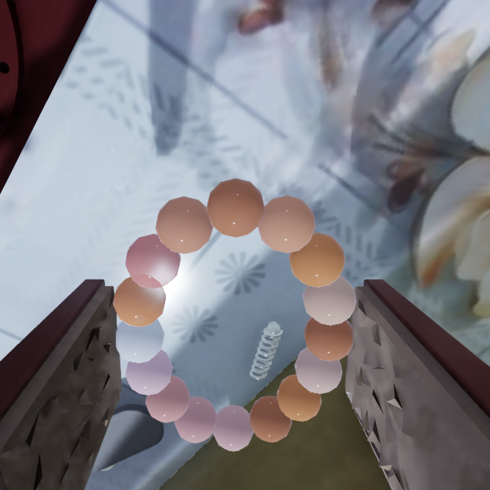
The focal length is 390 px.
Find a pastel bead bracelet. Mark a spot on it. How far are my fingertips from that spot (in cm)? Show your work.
Where the fingertips would meet: pixel (234, 339), depth ≈ 7.3 cm
Pastel bead bracelet: pixel (324, 330), depth ≈ 6.8 cm
Forward = object depth - fingertip depth = 6.8 - 7.3 = -0.5 cm
Right of the fingertips ≈ 1.6 cm
Down from the fingertips ≈ -0.3 cm
Straight-line distance = √(forward² + right² + down²) = √((-0.5)² + 1.6² + (-0.3)²) = 1.7 cm
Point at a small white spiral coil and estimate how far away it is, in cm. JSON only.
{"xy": [273, 326], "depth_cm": 12.4}
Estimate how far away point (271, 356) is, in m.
0.13
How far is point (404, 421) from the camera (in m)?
0.05
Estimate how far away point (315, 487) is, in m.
0.10
